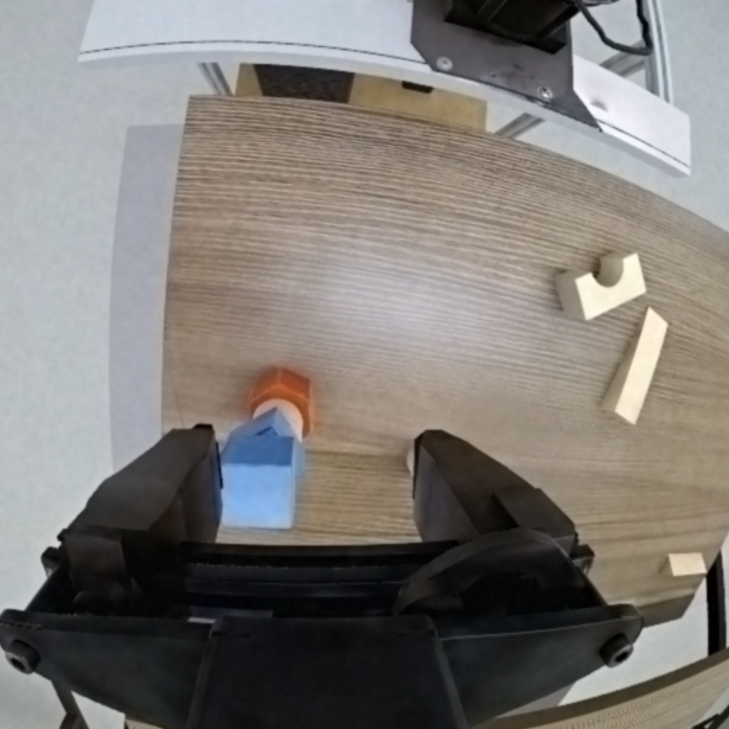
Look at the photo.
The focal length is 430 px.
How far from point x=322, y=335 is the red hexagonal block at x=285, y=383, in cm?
4.6
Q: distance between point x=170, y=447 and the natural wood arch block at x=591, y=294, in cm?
27.0
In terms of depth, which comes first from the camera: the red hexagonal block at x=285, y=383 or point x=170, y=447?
point x=170, y=447
